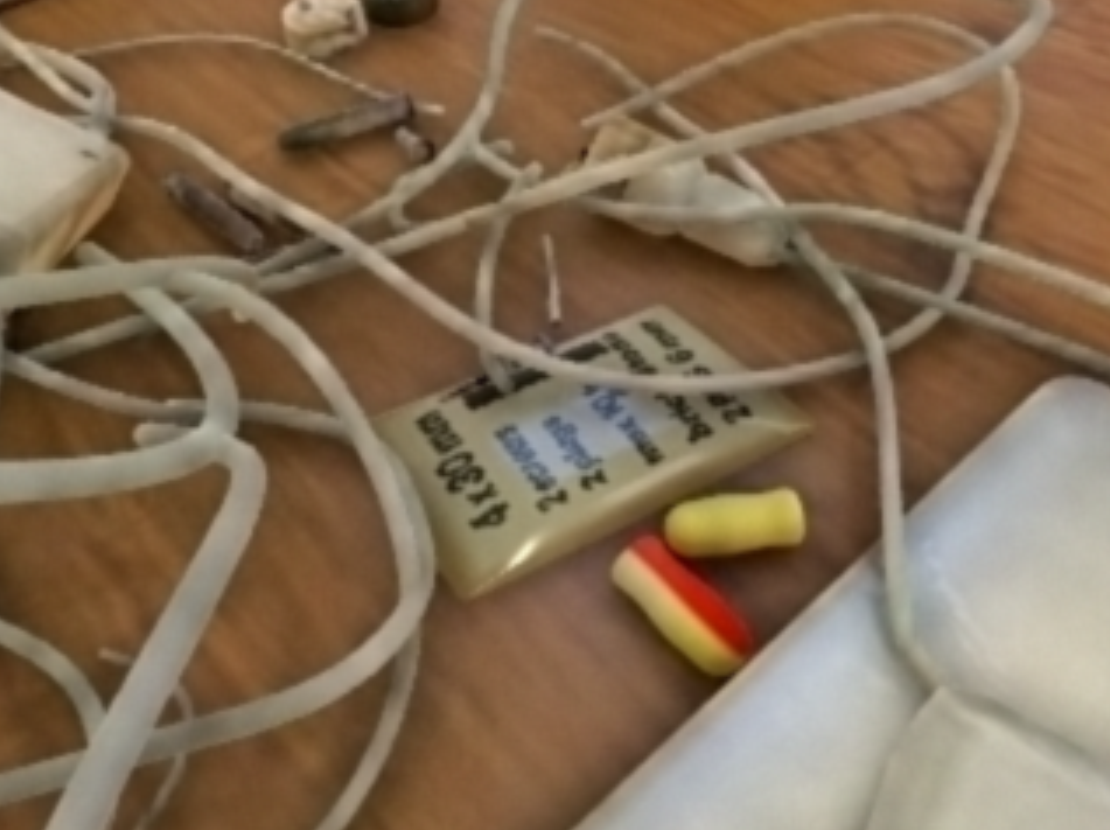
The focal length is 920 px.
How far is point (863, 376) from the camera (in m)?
0.203
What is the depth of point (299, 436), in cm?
20.1
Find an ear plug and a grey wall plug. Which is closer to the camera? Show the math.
Ear plug: at (695, 611), depth ≈ 16.0 cm
Grey wall plug: at (351, 124), depth ≈ 25.8 cm
Compare the depths: 16.0 < 25.8
Closer to the camera: ear plug
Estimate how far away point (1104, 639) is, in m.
0.150
